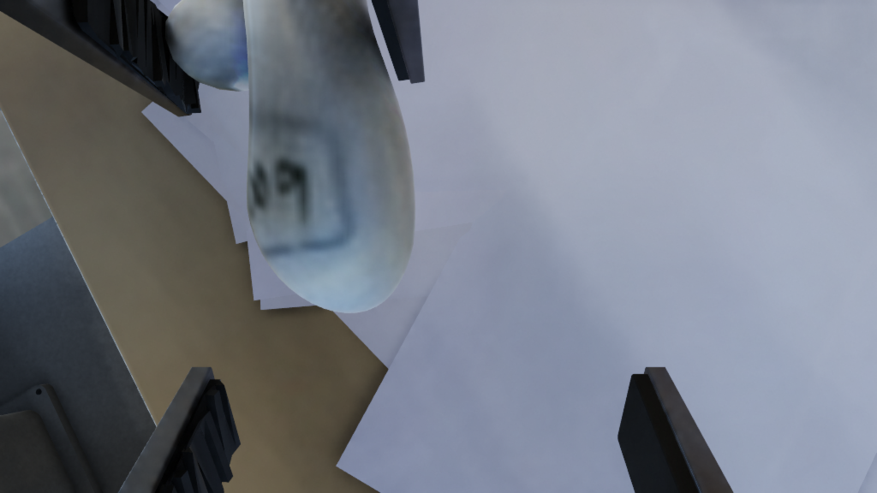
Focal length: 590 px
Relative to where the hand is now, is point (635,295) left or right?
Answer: right
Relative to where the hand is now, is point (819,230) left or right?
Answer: right
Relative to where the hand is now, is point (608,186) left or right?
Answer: right
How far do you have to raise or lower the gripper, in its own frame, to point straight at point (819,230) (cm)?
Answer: 4.7 cm down
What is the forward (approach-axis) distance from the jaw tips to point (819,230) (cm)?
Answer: 15.3 cm
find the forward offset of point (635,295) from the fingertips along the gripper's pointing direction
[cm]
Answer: 13.9 cm
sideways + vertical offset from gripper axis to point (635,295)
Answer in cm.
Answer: 9.4 cm to the right, then 7.3 cm down
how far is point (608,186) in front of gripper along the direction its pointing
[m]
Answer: 0.172 m
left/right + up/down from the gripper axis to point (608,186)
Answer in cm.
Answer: 8.4 cm to the right, then 3.3 cm down
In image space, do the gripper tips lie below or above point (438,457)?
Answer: above
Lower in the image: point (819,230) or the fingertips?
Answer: the fingertips
